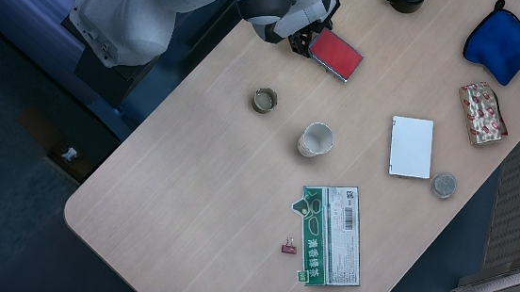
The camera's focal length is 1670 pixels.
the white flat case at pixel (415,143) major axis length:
0.14 meters
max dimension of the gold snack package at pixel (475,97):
0.15 meters
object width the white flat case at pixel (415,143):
0.10 meters
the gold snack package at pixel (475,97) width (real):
0.09 meters
